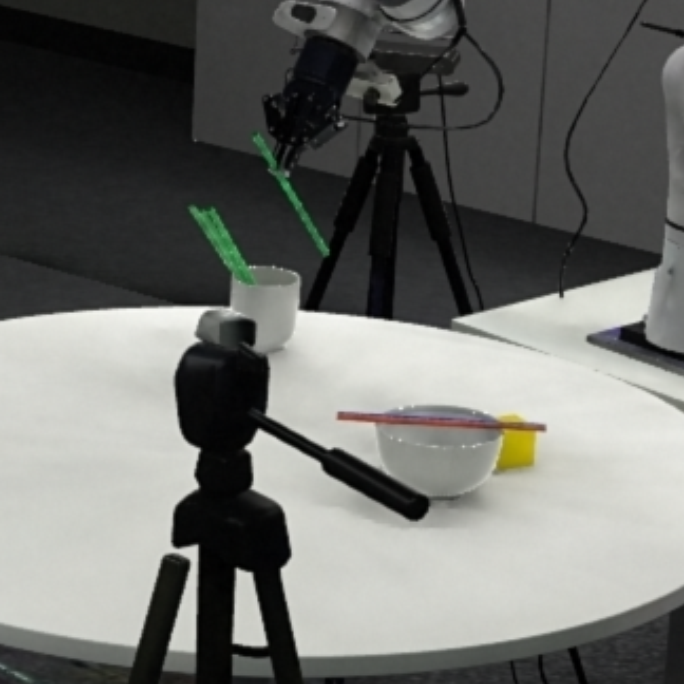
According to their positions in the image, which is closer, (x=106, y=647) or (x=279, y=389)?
(x=106, y=647)

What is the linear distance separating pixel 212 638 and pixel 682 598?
1115 mm

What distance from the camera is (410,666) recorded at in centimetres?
367.8

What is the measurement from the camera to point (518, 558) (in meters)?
3.945

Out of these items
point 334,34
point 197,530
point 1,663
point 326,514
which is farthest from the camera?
point 1,663

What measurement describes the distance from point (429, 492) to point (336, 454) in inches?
52.97

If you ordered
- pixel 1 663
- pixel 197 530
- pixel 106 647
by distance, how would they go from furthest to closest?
pixel 1 663
pixel 106 647
pixel 197 530

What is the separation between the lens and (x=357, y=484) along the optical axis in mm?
2724

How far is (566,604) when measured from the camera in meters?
3.821

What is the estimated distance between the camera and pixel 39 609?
3.732m

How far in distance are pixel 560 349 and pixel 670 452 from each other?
411mm

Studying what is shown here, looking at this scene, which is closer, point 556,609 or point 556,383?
point 556,609

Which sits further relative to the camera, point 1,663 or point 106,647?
point 1,663

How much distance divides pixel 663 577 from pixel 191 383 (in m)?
1.222

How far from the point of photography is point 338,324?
15.534ft

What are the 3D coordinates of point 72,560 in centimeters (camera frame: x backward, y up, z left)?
(-386.9, -24.1, 29.7)

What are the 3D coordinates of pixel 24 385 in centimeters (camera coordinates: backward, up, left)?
(-442.6, -5.5, 40.2)

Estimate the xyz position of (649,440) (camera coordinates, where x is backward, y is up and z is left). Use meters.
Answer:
(-4.349, -0.122, -0.381)

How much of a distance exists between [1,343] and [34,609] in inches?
35.63

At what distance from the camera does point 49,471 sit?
13.558ft

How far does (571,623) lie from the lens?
12.369 feet

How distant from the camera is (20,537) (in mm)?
3927

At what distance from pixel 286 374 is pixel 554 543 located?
0.639 meters
